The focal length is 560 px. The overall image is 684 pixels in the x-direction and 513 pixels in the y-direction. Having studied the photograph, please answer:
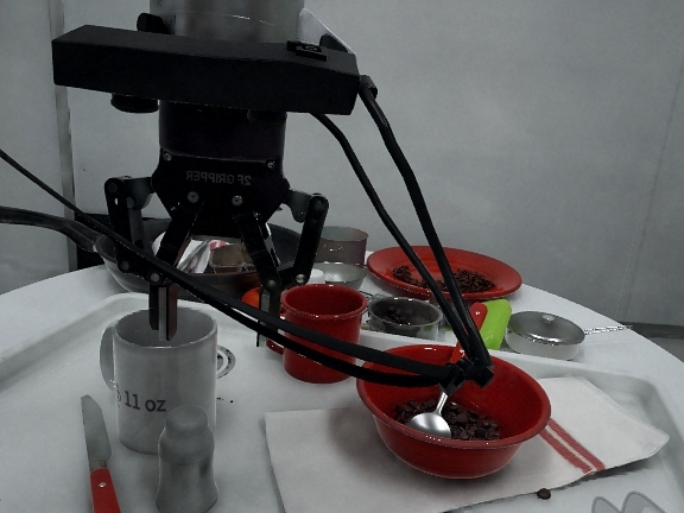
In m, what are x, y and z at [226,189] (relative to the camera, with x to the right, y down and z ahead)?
(-0.071, -0.041, 0.350)

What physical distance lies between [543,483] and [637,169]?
0.909 metres

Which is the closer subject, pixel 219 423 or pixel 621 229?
pixel 219 423

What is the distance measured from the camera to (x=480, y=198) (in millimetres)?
1167

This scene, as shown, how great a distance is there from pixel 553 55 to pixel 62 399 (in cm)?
101.7

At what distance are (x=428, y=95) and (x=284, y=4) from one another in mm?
840

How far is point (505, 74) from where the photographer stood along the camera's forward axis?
3.591 feet

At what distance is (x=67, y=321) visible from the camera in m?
0.632

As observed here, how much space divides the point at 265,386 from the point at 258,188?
0.284m

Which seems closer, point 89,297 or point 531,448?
point 531,448

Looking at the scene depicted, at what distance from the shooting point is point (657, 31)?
3.503ft

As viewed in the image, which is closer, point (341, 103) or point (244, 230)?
point (341, 103)

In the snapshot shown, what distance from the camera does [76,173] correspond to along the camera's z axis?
1161mm

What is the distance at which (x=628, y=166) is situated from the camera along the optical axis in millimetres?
1145

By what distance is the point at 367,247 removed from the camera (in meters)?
1.201

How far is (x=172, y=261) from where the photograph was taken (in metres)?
0.357

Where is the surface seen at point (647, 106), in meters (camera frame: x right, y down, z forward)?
(0.618, -0.304, 1.109)
